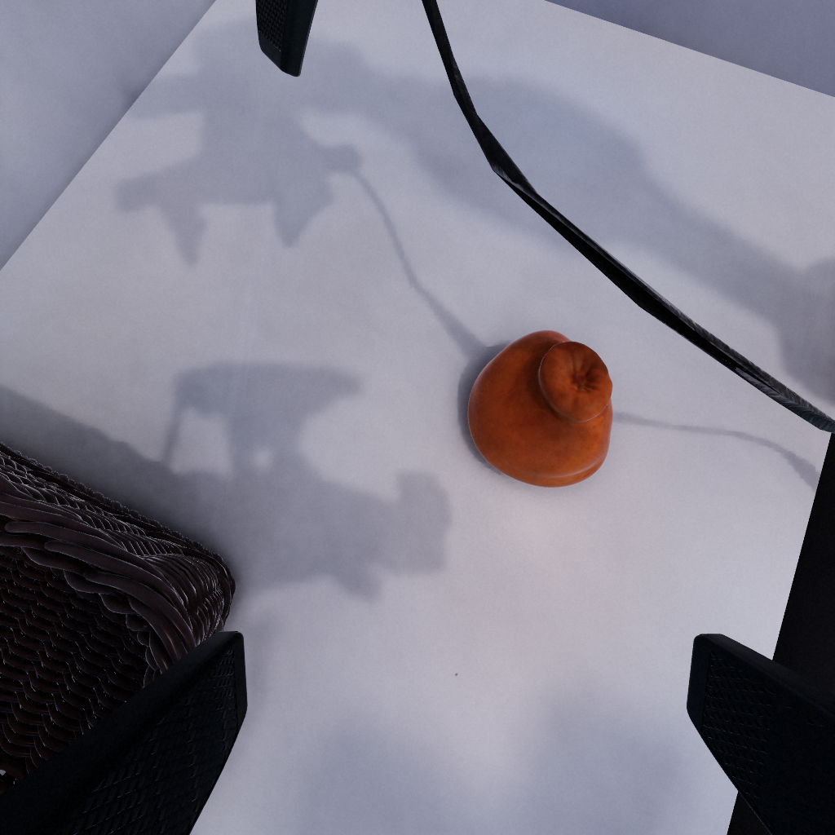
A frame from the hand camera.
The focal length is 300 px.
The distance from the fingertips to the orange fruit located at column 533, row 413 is 11 centimeters.
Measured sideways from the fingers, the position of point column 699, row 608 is 16 centimeters right.
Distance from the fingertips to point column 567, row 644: 16 centimeters.
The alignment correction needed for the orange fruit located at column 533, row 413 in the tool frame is 5 centimeters right and 5 centimeters up.
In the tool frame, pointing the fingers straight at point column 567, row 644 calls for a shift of 8 centimeters right and 9 centimeters down.
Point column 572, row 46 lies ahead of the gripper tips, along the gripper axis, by 23 centimeters.
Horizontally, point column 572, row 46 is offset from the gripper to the right.
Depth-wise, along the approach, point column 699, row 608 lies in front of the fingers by 11 centimeters.
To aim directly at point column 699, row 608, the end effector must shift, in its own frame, down.
